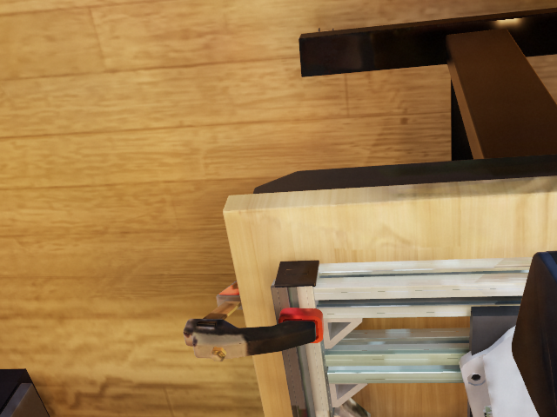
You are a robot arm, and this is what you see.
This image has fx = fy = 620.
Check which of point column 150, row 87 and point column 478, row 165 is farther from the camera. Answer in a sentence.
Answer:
Point column 150, row 87 sits farther back.
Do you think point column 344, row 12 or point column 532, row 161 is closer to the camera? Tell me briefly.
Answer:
Looks like point column 532, row 161.
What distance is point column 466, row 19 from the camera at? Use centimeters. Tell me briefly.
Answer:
Around 105.6cm.
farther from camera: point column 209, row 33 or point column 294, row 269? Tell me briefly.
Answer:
Point column 209, row 33, I'd say.
